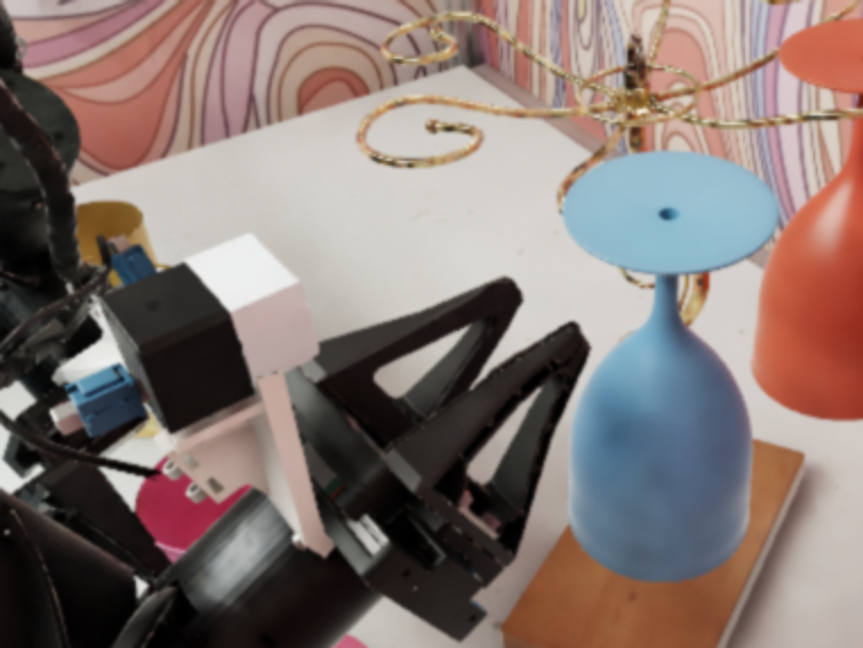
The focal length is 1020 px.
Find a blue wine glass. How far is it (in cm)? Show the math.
Pixel: (671, 445)
Opposite edges: (670, 152), (670, 582)
Span in the image = 582 − 152 = 430 px
Physical span ≈ 18.0 cm
Depth = focal length × physical span ÷ span in the image = 1020 × 18.0 ÷ 430 = 42.7 cm
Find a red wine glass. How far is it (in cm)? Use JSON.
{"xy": [861, 320], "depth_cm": 45.4}
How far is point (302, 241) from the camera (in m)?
1.001
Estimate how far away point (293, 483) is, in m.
0.291
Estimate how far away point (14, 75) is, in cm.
40.8
